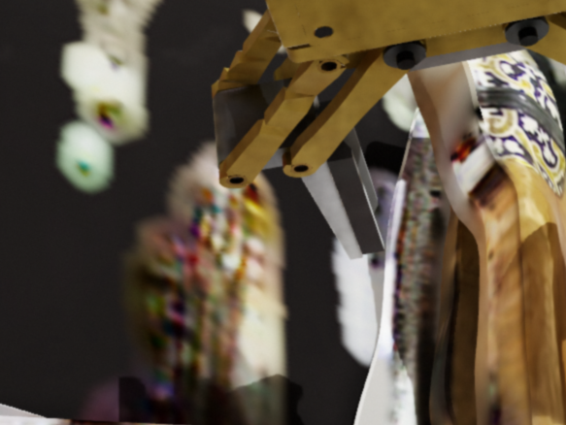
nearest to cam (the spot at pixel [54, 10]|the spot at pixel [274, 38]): The spot at pixel [274, 38].
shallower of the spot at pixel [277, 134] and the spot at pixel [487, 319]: The spot at pixel [277, 134].
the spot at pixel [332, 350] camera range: 50.0 cm.
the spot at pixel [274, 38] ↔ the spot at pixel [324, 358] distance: 19.3 cm.
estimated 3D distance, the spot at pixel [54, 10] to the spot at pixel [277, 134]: 20.9 cm.
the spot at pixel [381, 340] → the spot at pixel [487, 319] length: 8.9 cm.
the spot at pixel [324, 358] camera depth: 49.5 cm.
